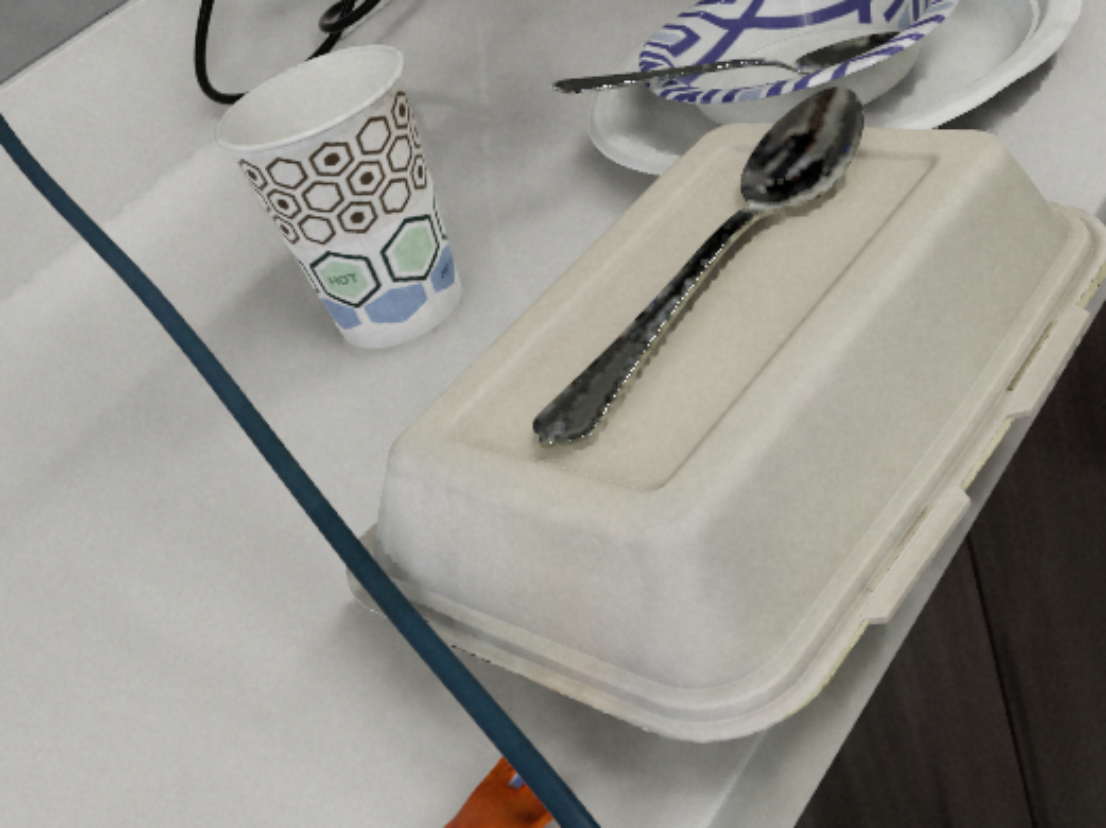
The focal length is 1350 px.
Prompt: What is the Euclidean distance between the metal spoon at pixel column 786, row 168 and the paper cup at pixel column 381, row 279?
(A) 39.8 cm
(B) 19.6 cm
Response: (B) 19.6 cm

Prompt: Would the paper cup at pixel column 381, row 279 go between two walls 3.1 cm apart?
(A) No
(B) Yes
Response: (A) No

Prompt: Between the paper cup at pixel column 381, row 279 and the metal spoon at pixel column 786, row 168, which is at greater depth?
(A) the metal spoon
(B) the paper cup
Response: (B) the paper cup

Prompt: How long is the paper cup at pixel column 381, row 279 please?
(A) 20.7 cm
(B) 32.0 cm
(C) 8.7 cm
(D) 13.4 cm
Response: (D) 13.4 cm

